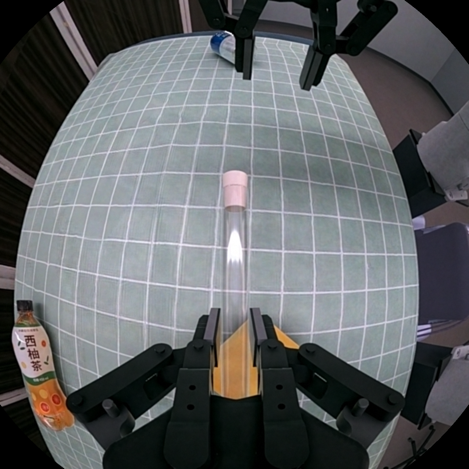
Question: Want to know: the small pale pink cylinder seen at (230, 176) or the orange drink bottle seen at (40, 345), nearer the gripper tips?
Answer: The small pale pink cylinder

